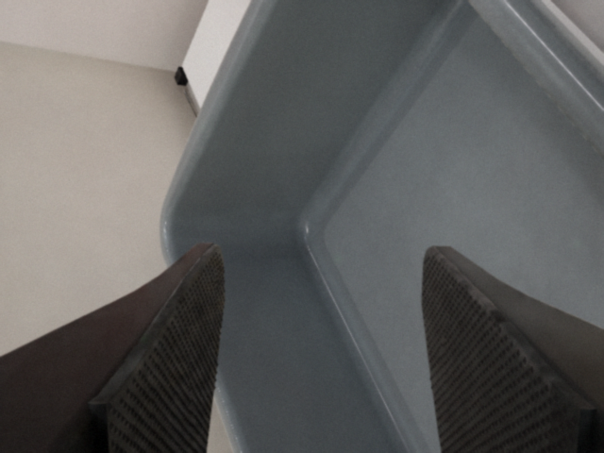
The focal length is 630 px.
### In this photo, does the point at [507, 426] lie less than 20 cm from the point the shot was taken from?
yep

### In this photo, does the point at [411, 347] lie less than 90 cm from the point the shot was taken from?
yep

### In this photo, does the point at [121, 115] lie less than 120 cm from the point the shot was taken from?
yep

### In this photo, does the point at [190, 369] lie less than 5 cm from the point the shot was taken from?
nope

